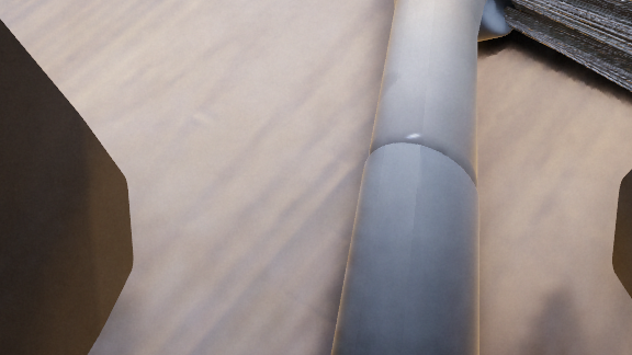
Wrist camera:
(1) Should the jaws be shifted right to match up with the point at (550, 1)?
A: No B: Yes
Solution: B: Yes
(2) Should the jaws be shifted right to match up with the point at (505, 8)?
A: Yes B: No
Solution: A: Yes
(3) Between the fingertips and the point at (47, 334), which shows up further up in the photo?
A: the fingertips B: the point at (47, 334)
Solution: A: the fingertips
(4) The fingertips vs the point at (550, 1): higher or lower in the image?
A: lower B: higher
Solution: A: lower
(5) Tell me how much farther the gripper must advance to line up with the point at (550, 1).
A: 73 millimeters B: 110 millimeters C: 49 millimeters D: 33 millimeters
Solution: C: 49 millimeters
